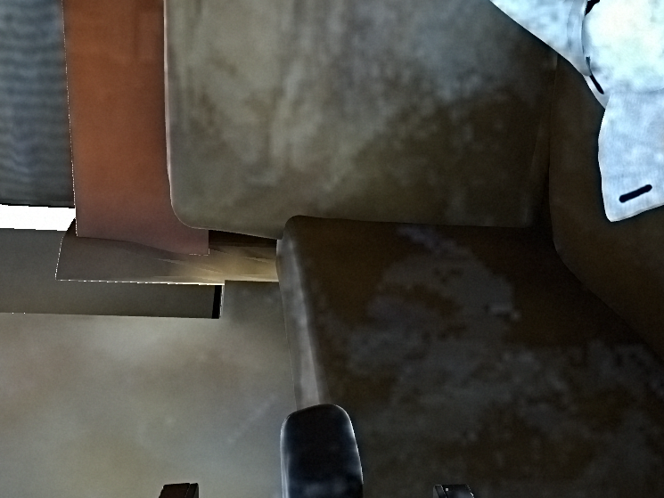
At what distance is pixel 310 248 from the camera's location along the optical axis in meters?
0.744

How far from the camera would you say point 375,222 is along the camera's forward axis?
32.00 inches

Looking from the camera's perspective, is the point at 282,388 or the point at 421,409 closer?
the point at 421,409

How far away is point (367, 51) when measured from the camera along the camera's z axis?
72.4 cm

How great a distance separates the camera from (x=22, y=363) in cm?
83.8

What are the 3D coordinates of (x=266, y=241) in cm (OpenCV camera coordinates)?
(-9.5, -1.0, 106.4)

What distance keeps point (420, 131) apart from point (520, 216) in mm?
155

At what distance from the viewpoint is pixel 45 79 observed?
3.304 feet

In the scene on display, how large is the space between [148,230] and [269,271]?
0.184m

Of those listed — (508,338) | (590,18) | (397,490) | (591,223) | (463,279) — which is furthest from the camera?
(463,279)

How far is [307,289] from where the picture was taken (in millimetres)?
667

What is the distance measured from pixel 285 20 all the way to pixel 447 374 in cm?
40.3

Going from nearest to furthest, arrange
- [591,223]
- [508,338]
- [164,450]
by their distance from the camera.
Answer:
[508,338]
[591,223]
[164,450]

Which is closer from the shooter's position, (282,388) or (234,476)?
(234,476)

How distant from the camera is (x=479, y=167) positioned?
77.9 cm

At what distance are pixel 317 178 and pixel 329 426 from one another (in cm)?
62.4

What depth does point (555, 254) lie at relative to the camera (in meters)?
0.747

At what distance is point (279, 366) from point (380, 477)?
464mm

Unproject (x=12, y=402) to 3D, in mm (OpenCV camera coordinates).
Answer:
(-345, 166, 775)

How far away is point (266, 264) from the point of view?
106.3 centimetres

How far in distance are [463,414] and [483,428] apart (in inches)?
0.72

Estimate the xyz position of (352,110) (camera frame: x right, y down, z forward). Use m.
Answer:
(0.021, -0.143, 0.752)
